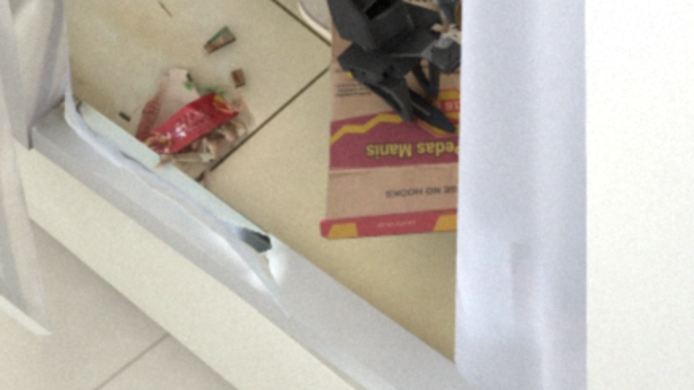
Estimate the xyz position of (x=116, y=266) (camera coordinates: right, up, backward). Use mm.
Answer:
(-271, -84, -4081)

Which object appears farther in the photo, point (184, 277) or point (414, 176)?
point (184, 277)

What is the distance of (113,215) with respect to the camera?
3.98 meters

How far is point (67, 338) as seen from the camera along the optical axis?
4.10 m

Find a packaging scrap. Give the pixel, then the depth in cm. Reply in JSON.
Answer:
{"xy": [171, 100], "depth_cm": 399.5}

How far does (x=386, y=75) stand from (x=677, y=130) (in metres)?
0.97

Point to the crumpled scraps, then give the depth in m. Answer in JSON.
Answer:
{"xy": [231, 135], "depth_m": 3.958}

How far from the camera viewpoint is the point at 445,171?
363.0 cm

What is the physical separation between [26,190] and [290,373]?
46.4 cm

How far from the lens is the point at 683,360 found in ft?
9.55

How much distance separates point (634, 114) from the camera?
269.1cm

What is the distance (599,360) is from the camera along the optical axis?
3.04m

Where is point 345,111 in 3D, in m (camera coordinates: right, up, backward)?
(-0.002, 0.089, -3.681)

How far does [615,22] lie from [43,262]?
166.0cm

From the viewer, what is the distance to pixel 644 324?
292.2 centimetres

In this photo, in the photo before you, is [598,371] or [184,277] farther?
[184,277]

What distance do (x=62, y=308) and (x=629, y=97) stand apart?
156.5cm

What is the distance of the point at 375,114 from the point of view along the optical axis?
3675 mm
